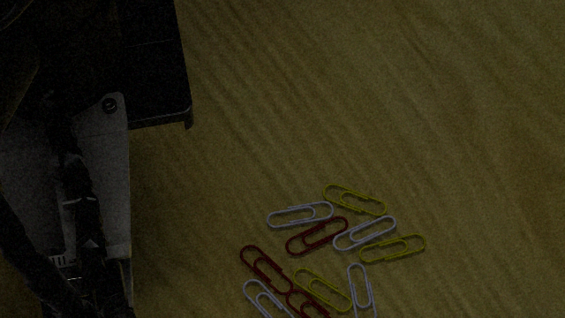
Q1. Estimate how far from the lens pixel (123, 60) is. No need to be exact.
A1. 74 cm

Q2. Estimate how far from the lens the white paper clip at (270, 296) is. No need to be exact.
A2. 80 cm

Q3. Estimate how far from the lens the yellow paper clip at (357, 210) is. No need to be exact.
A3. 82 cm

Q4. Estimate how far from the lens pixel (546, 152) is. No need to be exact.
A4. 83 cm

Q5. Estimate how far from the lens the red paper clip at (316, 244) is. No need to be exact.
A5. 81 cm

